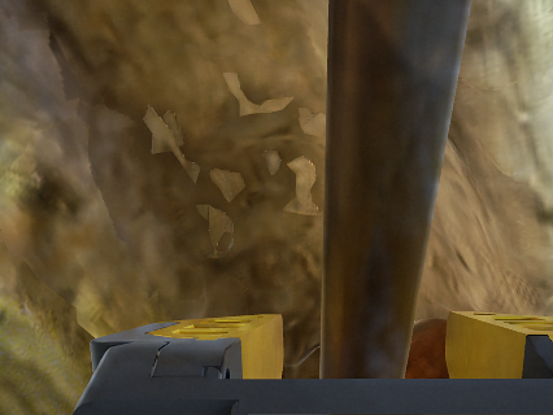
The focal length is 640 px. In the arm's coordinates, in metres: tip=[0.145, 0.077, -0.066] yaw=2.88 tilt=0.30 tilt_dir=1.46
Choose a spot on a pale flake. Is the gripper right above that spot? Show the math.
Pale flake: pixel (310, 209)
Going straight down, the gripper lands at: (361, 304)
Error right in the image: about -0.013 m
Error up in the image: about -0.001 m
Image right, in the arm's axes = (cos(yaw), sin(yaw)) = (cos(2.88), sin(2.88)) = (-0.966, 0.259)
Image up, in the arm's axes = (-sin(yaw), cos(yaw)) = (-0.259, -0.966)
Move = error right * image right + error up * image up = -0.013 * (-0.966, 0.259) + (-0.001) * (-0.259, -0.966) = (0.013, -0.002) m
New position = tip + move = (0.145, 0.077) + (0.013, -0.002) = (0.158, 0.075) m
Length of the move = sqrt(0.013^2 + (-0.002)^2) = 0.013 m
Lined up (within 0.02 m)? 0.013 < 0.02, so yes
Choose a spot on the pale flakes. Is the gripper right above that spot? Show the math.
Pale flakes: pixel (156, 123)
Going straight down, the gripper lands at: (361, 304)
Error right in the image: about -0.063 m
Error up in the image: about 0.035 m
Image right, in the arm's axes = (cos(yaw), sin(yaw)) = (cos(2.88), sin(2.88)) = (-0.966, 0.259)
Image up, in the arm's axes = (-sin(yaw), cos(yaw)) = (-0.259, -0.966)
Move = error right * image right + error up * image up = -0.063 * (-0.966, 0.259) + 0.035 * (-0.259, -0.966) = (0.052, -0.050) m
New position = tip + move = (0.145, 0.077) + (0.052, -0.050) = (0.197, 0.027) m
Length of the move = sqrt(0.052^2 + (-0.050)^2) = 0.072 m
Lined up (within 0.02 m)? 0.072 >= 0.02, so no
